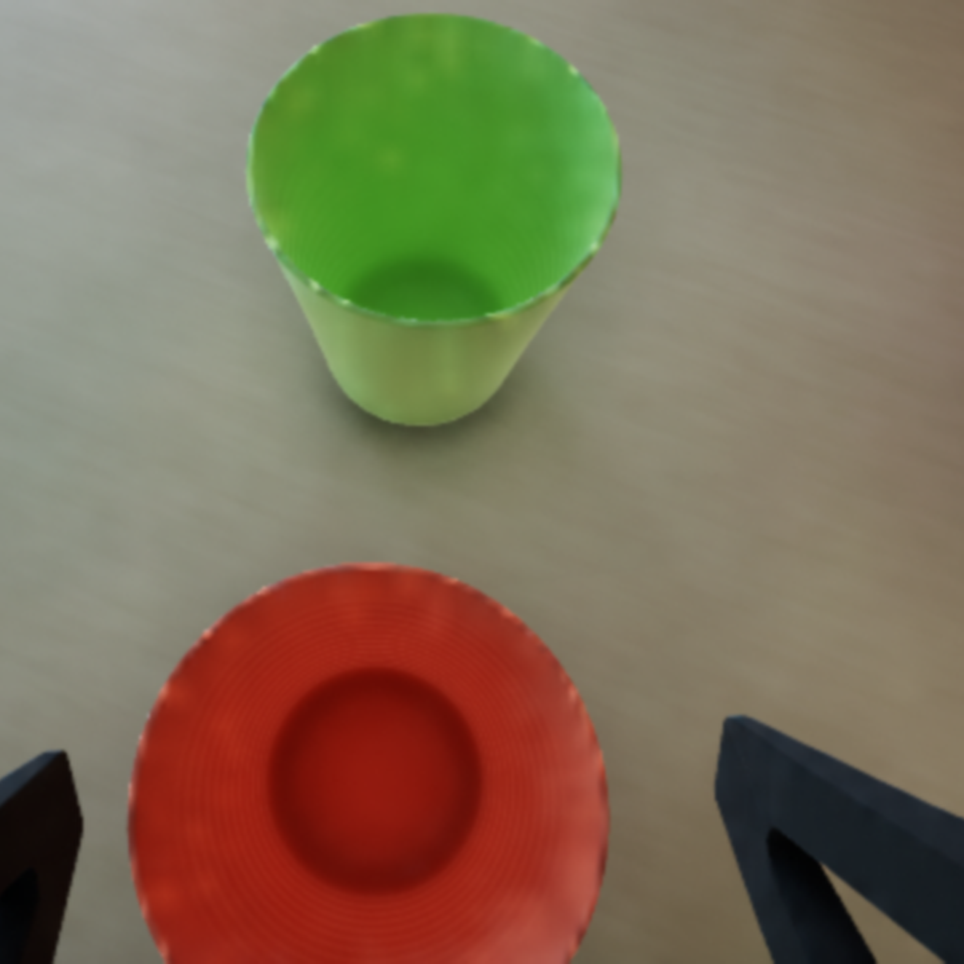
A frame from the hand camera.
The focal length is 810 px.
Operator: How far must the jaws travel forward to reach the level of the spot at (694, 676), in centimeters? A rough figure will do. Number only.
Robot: 9
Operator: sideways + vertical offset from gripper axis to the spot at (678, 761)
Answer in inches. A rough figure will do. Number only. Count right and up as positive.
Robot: [3, -3]
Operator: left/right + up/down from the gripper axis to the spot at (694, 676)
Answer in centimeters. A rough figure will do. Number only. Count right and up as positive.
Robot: [8, -5]
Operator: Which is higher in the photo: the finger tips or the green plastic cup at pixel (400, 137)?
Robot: the green plastic cup at pixel (400, 137)
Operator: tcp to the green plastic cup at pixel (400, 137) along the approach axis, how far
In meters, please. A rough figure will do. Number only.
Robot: 0.14
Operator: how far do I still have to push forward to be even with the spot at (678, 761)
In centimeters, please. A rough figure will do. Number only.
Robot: 8
